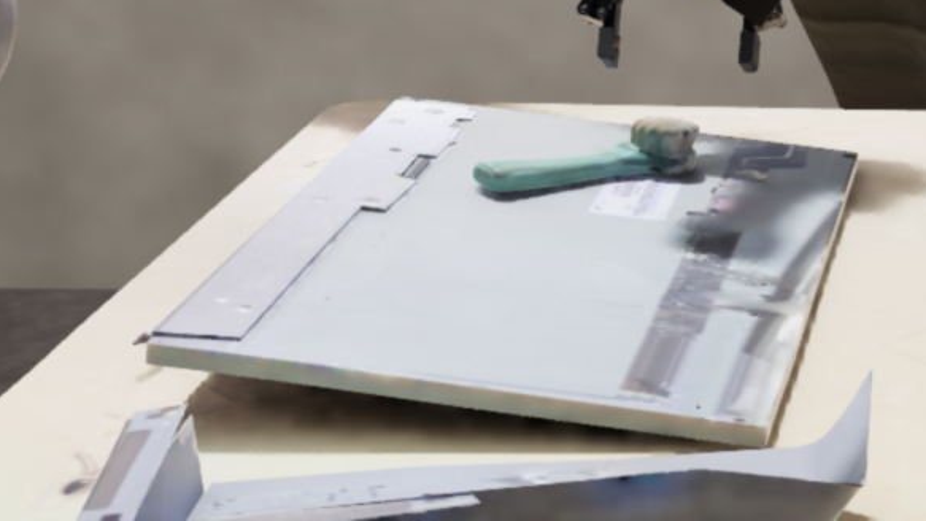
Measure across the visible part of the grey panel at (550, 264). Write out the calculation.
Physical size ≈ 26.7 cm
Opposite edges: (262, 225), (812, 300)
Size in the image = √((812 - 262)² + (300 - 225)²) = 555 px
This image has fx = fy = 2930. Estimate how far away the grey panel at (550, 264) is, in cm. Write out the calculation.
Distance = focal length · physical size / size in the image = 2930 · 26.7 / 555 = 141.0 cm
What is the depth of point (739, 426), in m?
1.21
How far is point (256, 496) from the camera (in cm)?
115.8
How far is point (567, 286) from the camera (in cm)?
137.0
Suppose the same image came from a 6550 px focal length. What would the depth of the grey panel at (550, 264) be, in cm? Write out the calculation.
Distance = focal length · physical size / size in the image = 6550 · 26.7 / 555 = 315.1 cm
